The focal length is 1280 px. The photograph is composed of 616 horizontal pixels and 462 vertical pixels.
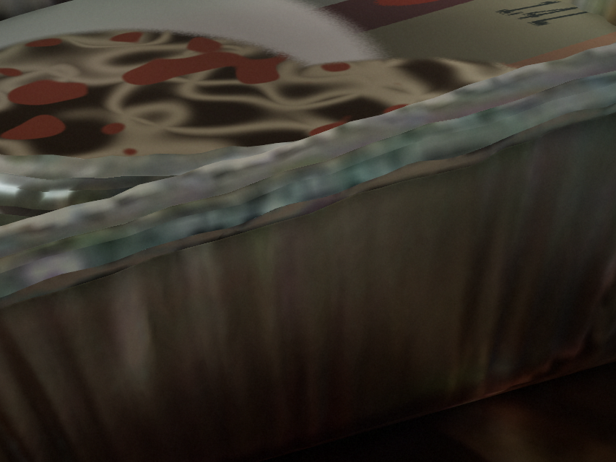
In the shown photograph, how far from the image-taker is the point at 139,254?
5.03 inches

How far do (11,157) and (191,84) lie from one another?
100mm

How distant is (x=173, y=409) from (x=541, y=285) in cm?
5.7

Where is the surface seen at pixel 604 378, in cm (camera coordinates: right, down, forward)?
(5.0, 2.5, 21.7)

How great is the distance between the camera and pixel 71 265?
12.5 centimetres

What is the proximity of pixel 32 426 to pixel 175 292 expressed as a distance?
0.028 metres

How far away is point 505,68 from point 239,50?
6.0cm

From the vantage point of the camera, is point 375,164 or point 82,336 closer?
point 375,164

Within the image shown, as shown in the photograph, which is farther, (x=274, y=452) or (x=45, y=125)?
(x=45, y=125)

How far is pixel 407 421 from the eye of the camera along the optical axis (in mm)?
209

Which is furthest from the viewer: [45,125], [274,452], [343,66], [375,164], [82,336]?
[343,66]

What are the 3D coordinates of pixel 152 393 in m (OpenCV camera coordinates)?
(-0.021, 0.021, 0.169)

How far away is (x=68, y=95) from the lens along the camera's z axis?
265mm

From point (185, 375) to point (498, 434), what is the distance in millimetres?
60

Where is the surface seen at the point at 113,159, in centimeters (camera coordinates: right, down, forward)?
(-2.6, -0.9, 16.9)

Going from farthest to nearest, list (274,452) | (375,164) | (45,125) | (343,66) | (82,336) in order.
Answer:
(343,66)
(45,125)
(274,452)
(82,336)
(375,164)

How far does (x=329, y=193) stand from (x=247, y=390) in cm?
5.3

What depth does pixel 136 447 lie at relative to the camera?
0.581ft

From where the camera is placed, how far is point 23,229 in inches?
5.29

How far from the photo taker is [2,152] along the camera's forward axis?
0.783 feet

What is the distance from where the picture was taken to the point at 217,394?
0.176 m

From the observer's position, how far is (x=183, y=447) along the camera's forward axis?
0.598ft

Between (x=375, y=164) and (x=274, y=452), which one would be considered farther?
(x=274, y=452)
